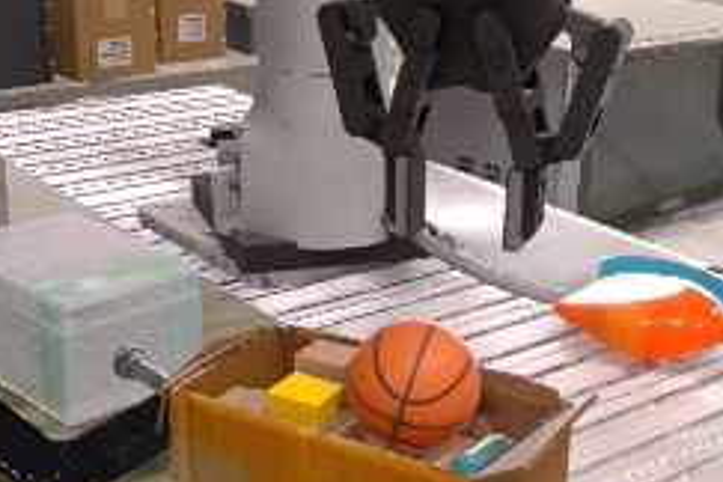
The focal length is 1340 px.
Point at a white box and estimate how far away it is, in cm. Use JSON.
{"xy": [40, 290], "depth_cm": 85.9}
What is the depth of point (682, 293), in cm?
100.2
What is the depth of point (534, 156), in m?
0.567
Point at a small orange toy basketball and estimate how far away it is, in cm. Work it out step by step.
Pixel: (423, 403)
Endpoints: (413, 319), (413, 451)
Span in pixels = 451 − 319 = 132 px
True span ≈ 6.0 cm
Distance from the camera = focal length × true span / span in pixels = 1340 × 6.0 / 132 = 60.9 cm
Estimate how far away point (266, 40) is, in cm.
106.9
